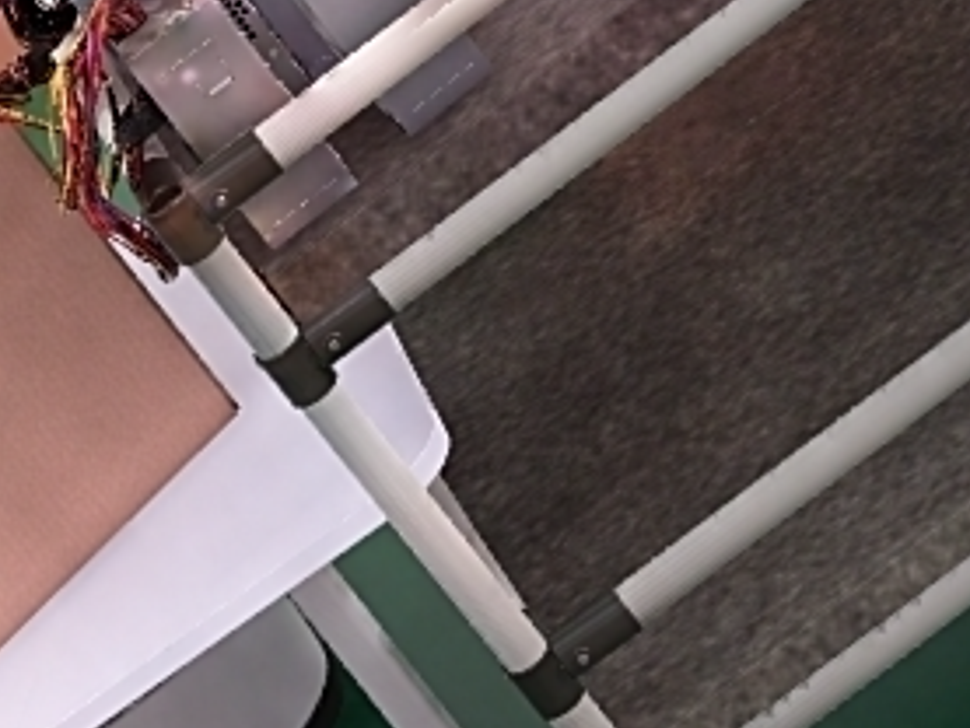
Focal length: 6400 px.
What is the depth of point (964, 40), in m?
4.323
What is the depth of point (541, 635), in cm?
386.3
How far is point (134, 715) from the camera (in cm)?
481.5
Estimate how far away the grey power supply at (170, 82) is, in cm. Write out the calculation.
Real span ≈ 14.1 cm
Endpoints: (87, 209), (220, 6)
Span in the image = √((220 - 87)² + (209 - 6)²) = 243 px
Depth = focal length · real span / span in the image = 6400 · 14.1 / 243 = 371.4 cm
